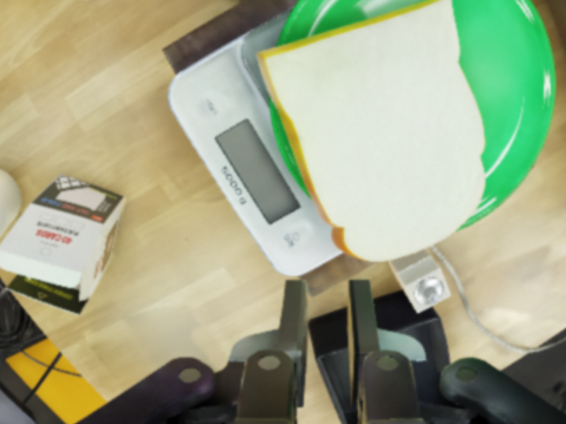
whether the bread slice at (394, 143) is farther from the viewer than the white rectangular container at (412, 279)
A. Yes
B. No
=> B.
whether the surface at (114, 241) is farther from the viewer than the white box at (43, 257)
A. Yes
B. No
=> A.
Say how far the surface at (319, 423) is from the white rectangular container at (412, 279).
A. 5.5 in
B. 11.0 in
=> B.
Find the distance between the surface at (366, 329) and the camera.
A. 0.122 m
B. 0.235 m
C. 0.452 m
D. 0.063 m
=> A.
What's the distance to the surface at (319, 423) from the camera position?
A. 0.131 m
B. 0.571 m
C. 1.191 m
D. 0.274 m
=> B.
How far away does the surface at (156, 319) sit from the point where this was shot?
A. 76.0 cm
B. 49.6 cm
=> B.
